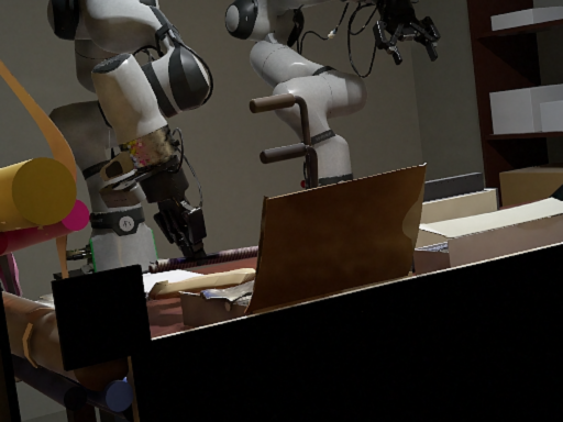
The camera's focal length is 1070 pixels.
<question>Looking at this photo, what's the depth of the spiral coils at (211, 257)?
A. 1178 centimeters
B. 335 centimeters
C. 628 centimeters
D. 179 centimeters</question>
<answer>D.</answer>
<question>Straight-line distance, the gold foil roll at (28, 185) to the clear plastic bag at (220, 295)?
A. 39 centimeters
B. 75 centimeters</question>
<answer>A.</answer>
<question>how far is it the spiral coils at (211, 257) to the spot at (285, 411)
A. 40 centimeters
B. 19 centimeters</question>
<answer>A.</answer>
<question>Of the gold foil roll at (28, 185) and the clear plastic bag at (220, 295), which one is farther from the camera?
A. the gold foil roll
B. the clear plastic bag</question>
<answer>B.</answer>
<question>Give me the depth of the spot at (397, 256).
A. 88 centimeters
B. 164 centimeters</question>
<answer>B.</answer>
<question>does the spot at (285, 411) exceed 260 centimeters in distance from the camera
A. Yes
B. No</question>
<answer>B.</answer>
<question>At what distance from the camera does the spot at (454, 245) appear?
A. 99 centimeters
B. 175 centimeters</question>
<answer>B.</answer>
